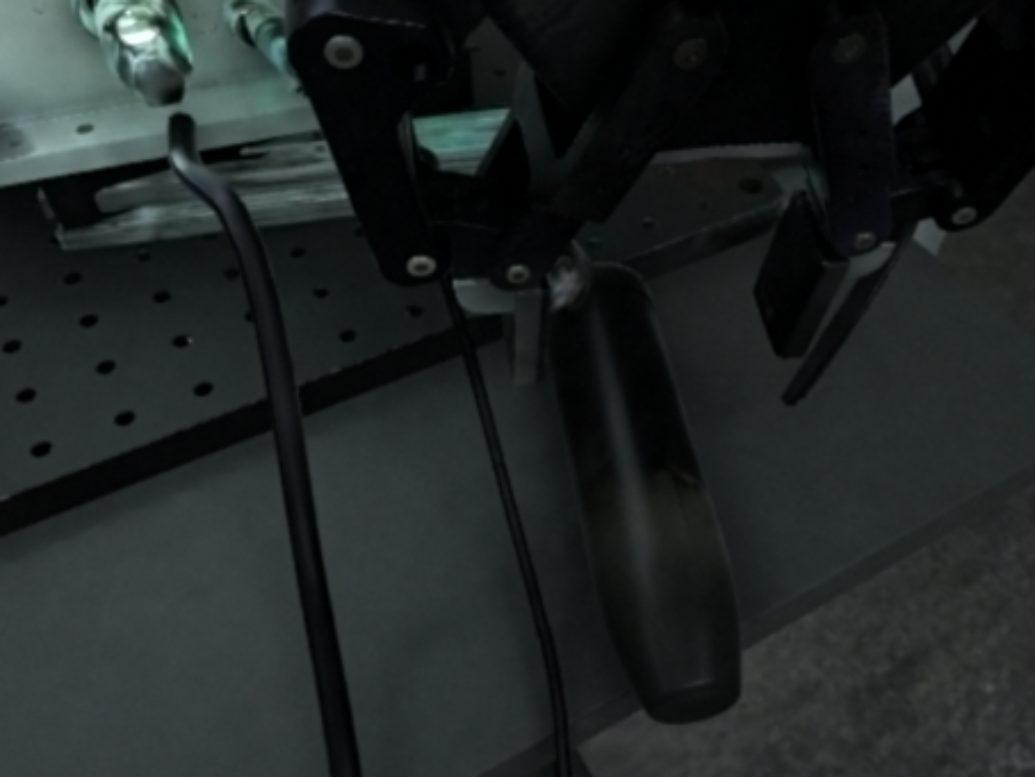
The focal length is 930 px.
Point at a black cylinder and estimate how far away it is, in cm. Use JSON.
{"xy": [680, 630], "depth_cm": 23.5}
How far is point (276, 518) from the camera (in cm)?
29.5
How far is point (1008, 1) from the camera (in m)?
0.151
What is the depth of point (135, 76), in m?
0.257
